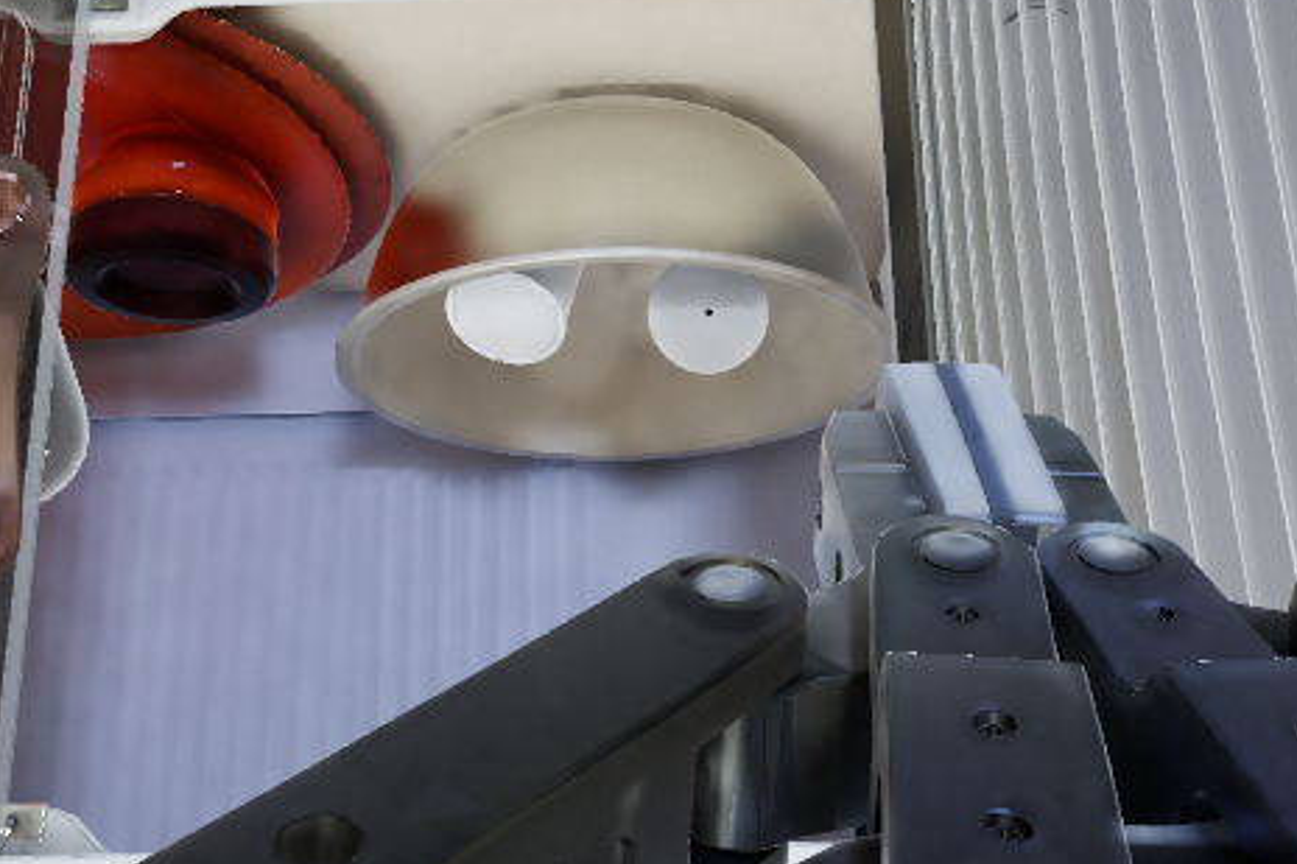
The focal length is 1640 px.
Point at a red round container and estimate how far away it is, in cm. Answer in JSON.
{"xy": [146, 160], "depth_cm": 50.1}
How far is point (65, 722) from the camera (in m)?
0.607
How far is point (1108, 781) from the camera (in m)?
0.090
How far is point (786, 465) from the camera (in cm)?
63.3
